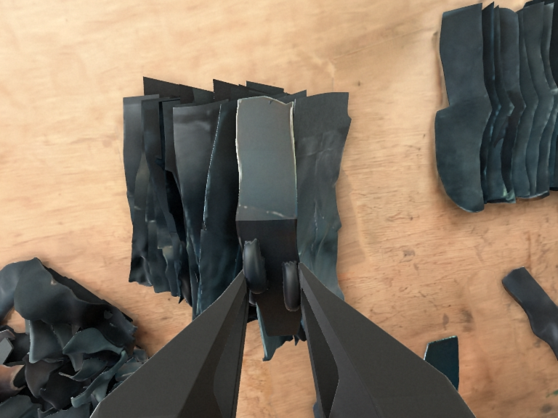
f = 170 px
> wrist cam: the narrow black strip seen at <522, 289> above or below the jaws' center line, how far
10.8 cm down in the wrist view.
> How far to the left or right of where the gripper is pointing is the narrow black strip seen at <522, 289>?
33.3 cm right or so.
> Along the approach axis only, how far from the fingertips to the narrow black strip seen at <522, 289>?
6.2 cm.
